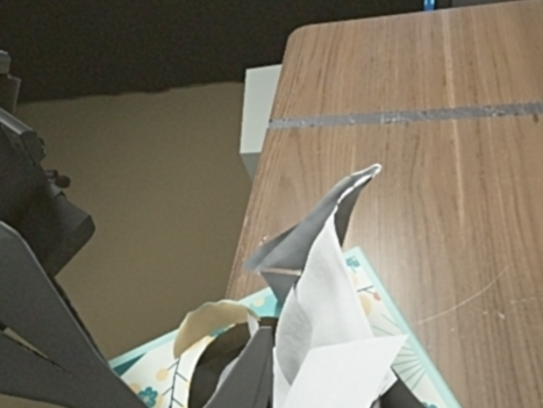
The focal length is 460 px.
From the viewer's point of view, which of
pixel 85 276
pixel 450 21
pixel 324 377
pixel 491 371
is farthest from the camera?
pixel 85 276

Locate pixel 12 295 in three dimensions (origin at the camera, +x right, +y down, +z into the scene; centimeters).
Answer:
(-7.1, 2.5, 13.0)

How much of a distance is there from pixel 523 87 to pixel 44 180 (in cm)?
50.9

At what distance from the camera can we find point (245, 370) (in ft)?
0.268

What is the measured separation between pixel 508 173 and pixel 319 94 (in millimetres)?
253

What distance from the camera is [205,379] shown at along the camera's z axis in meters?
0.186

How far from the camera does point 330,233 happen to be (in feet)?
0.300

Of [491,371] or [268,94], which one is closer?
[491,371]

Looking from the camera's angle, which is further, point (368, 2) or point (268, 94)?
point (368, 2)

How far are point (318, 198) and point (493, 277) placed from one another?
0.187 m

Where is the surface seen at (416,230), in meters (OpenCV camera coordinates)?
(0.137, 0.025, 0.426)

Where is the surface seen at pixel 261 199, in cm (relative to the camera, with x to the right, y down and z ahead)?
(-1.0, -0.4, 50.2)

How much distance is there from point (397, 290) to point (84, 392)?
12.09 inches

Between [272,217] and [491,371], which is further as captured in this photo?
[272,217]

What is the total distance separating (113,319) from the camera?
1.524 m

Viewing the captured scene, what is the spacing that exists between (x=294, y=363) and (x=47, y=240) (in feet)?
0.380

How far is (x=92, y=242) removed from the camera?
1.775 m

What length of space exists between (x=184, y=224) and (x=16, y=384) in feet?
5.277

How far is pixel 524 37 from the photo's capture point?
56.6 cm

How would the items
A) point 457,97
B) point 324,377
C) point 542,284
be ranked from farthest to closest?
1. point 457,97
2. point 542,284
3. point 324,377

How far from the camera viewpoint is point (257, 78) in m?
1.648

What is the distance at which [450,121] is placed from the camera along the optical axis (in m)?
0.506

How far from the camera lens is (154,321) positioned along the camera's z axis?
4.849 feet
